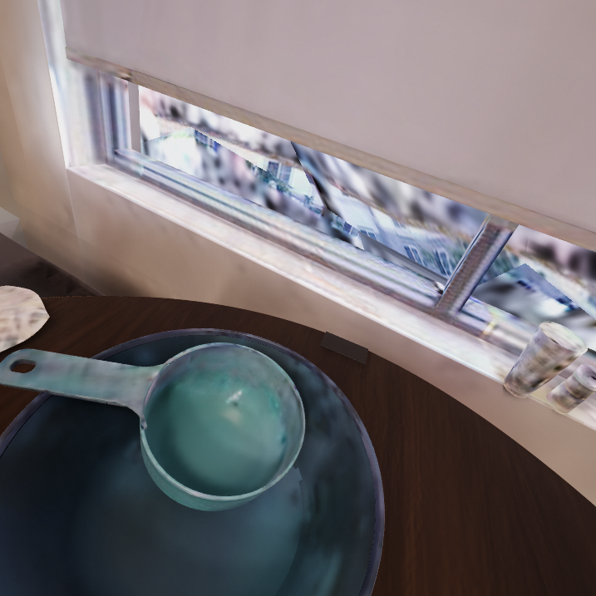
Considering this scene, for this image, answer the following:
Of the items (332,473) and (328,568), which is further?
(332,473)

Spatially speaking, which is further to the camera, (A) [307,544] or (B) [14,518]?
(A) [307,544]

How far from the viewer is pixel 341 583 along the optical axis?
133 mm

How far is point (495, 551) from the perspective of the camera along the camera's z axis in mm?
205

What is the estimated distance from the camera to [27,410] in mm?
143

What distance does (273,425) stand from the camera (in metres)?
0.213

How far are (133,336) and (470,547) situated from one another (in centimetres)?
30.1

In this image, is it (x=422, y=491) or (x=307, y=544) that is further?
(x=422, y=491)

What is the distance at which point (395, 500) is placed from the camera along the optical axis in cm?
21.7

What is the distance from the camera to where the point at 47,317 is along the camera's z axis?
0.857 ft

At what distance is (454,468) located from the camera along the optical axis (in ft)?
0.818

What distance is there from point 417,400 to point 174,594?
0.236 meters

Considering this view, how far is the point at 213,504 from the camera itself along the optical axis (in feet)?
0.484

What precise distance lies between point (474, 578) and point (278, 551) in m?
0.124

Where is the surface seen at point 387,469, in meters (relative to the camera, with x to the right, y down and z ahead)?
(0.068, 0.131, 0.235)

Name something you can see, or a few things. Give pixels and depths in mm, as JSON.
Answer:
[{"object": "mottled cup", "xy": [525, 377], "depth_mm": 629}, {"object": "teal scoop", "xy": [189, 430], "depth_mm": 210}, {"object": "small mottled jar", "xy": [574, 393], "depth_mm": 617}]

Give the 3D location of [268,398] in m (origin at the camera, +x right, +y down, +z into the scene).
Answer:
(-0.020, 0.072, 0.220)

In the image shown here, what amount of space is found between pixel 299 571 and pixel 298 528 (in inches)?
0.93
